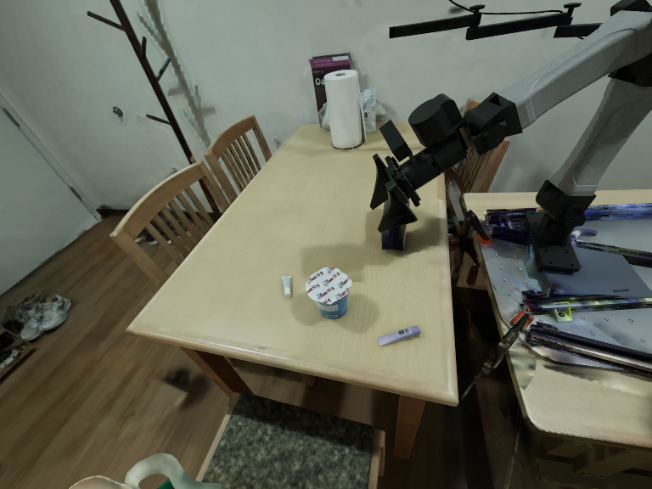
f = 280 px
[INFO] camera range to the paper towel roll at (348, 96): 112.1 cm
[INFO] the chair at (124, 238) or the blue cup at (331, 280) in front: the blue cup
[INFO] closer to viewer pixel (454, 356) vs pixel (441, 63): pixel (454, 356)
[INFO] pixel (193, 147) distance to camera: 187.2 cm
[INFO] extra camera distance pixel (238, 28) compared to pixel (306, 317): 69.8 cm
